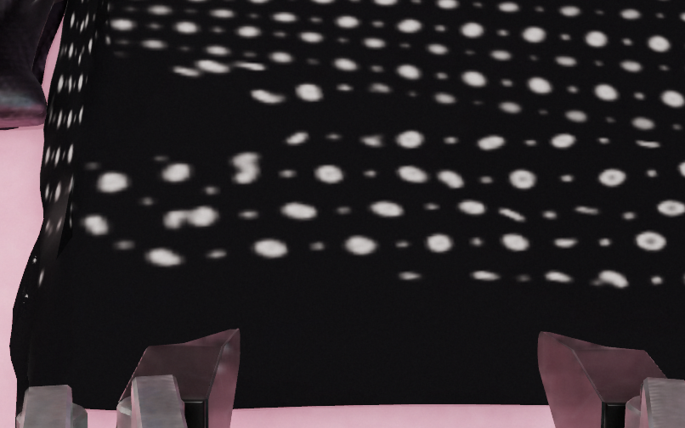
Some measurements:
How far is the spot at pixel 462,228 from me, looking through this camera (cm)? Tell me briefly. I'd estimate 41.4 centimetres.
How far is the spot at pixel 541,227 from me, looking through this camera (cm)? Tell me briefly. I'd estimate 41.4 centimetres.
How far is the spot at pixel 145,391 from me, looking through this camera (cm)? Tell me briefly. I'd estimate 15.1 centimetres.
How far is the spot at pixel 367,371 from me, looking through this camera (cm)? Tell me briefly. I'd estimate 38.9 centimetres.
How far is the spot at pixel 210,344 from me, looking through this camera (cm)? Tell me briefly. I'd estimate 20.3 centimetres.
How far is the spot at pixel 558,320 from me, looking through this camera (cm)? Tell me briefly. I'd estimate 39.7 centimetres.
